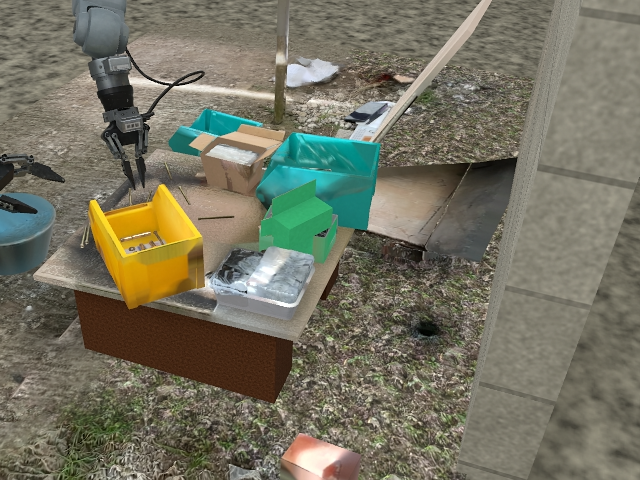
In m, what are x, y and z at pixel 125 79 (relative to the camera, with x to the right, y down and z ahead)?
(-0.374, -0.309, 1.359)

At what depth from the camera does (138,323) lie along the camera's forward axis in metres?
1.37

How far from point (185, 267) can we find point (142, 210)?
0.23 m

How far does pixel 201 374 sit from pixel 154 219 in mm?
324

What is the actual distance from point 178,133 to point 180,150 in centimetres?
5.5

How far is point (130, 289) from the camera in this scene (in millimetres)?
1219

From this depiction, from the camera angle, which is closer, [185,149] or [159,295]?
[159,295]

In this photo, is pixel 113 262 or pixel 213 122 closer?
pixel 113 262

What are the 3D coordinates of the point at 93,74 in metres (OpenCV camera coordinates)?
(-0.430, -0.314, 1.341)

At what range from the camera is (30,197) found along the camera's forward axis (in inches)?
67.50

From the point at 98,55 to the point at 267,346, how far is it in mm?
637

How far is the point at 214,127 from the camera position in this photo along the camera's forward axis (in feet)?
7.10

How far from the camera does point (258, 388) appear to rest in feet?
4.47

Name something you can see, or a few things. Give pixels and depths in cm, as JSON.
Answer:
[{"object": "brown cardboard box", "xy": [232, 176], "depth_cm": 155.3}, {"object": "yellow bin", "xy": [132, 271], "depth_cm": 120.2}, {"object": "grey plastic tub", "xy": [266, 306], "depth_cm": 123.0}]

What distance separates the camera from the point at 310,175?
4.685ft

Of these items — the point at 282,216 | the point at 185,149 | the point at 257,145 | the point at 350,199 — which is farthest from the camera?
the point at 185,149

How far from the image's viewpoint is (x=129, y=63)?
129.6cm

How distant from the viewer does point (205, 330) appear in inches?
51.94
